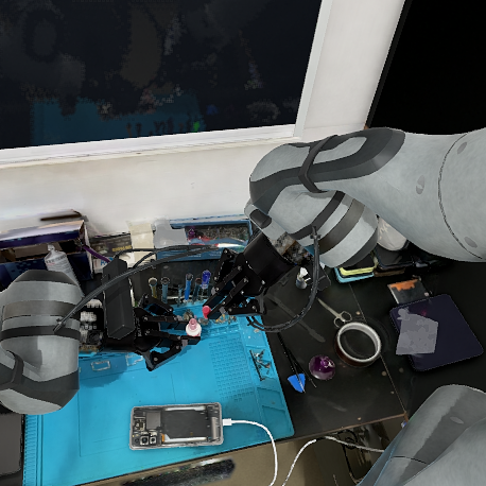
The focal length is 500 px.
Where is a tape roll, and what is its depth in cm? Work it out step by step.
Location: (349, 326)
Opposite edges: (341, 327), (374, 361)
Size in pixels = sqrt((374 - 341)^2 + (361 - 327)^2) = 47 px
Actual size: about 8.9 cm
Depth = focal length * actual size / size in pixels = 500 * 8.9 / 47 = 94.7 cm
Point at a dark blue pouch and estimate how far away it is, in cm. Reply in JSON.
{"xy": [457, 347], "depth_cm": 101.0}
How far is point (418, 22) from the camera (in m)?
0.843
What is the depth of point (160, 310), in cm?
88.3
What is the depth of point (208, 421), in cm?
88.2
